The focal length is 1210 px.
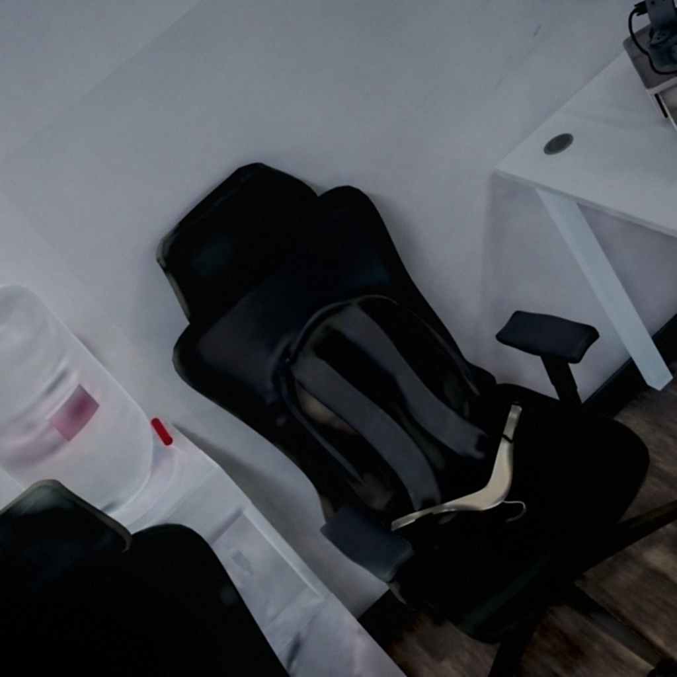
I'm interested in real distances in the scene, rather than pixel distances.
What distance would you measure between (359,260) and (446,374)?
291 mm

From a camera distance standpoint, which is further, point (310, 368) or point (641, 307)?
point (641, 307)

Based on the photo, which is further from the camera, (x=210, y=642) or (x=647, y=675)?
(x=647, y=675)

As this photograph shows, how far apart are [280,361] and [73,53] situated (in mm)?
707

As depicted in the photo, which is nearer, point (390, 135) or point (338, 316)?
point (338, 316)

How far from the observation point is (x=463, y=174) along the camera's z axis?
2.648m

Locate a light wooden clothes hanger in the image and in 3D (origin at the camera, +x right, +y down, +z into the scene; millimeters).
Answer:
(503, 468), at (325, 256, 2384)

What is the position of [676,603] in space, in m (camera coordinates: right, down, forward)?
(0.704, 0.552, 2.524)

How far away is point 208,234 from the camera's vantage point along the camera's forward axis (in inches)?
91.49

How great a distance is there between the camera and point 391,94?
2.518 meters

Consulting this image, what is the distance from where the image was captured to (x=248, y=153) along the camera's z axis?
241.5 cm

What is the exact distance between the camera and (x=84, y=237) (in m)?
2.315

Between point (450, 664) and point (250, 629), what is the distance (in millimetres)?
859

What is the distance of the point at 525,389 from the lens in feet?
8.390

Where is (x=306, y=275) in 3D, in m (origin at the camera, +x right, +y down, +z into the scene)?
(-0.064, -0.127, 2.430)

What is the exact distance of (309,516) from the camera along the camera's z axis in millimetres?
2721

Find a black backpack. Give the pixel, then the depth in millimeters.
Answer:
(345, 375), 2359 millimeters

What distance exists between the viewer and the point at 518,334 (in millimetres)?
2398

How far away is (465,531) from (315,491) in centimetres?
47.4
